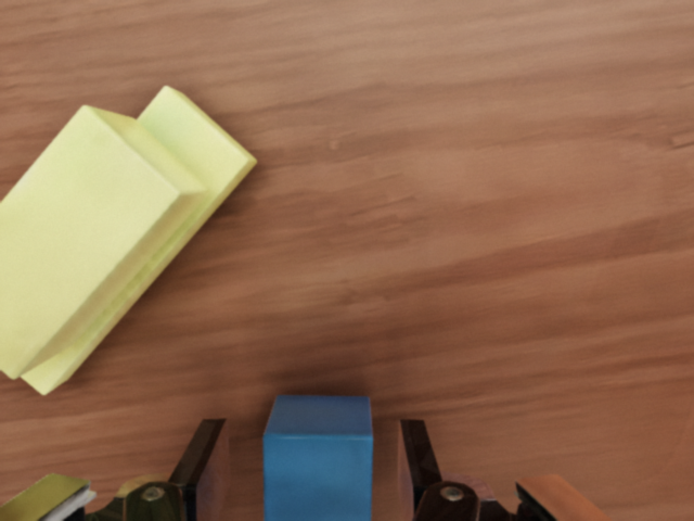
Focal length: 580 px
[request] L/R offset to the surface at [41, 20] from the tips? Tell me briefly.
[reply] Estimate: 7.7 cm left.
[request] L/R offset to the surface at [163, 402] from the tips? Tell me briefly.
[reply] Estimate: 4.8 cm left.
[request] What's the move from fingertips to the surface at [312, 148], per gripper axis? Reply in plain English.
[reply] 0.0 cm left, 8.6 cm up and 1.3 cm forward from the fingertips.
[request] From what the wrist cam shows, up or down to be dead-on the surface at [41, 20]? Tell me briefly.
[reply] Up.
